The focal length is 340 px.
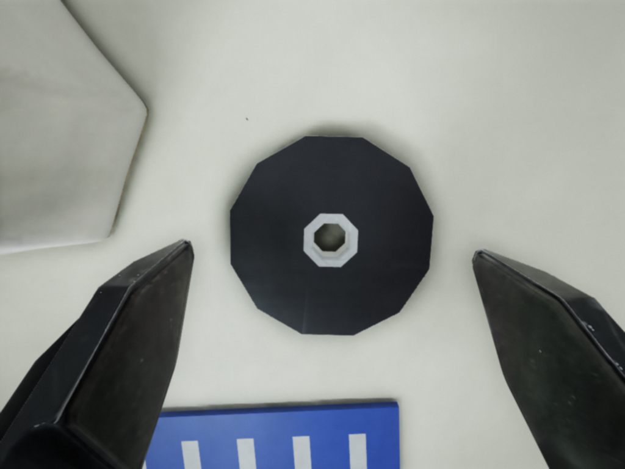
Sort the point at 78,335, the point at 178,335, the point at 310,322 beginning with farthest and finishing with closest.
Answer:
the point at 310,322 → the point at 178,335 → the point at 78,335

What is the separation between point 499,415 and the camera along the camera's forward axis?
0.121m

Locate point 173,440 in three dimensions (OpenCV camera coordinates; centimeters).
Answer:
(-5.0, 7.4, 12.1)

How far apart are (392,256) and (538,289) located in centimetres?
3.9

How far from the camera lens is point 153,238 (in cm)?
11.2

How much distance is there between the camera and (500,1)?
9.9 cm

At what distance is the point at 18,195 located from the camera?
75mm

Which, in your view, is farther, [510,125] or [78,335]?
[510,125]

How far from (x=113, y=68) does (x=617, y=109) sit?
0.507 feet

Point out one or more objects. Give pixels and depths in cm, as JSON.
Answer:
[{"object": "black disc", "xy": [403, 217], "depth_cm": 9.9}]

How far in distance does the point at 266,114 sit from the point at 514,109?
3.03 inches

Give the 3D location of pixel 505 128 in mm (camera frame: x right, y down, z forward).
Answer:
(60, -33, 105)

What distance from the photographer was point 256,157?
4.23 inches

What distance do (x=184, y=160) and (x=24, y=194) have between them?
4.2 cm

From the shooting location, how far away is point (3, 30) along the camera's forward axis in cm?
6.9

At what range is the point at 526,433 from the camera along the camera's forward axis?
4.82 inches

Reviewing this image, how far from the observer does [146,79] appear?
0.341 ft

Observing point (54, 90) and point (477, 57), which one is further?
point (477, 57)
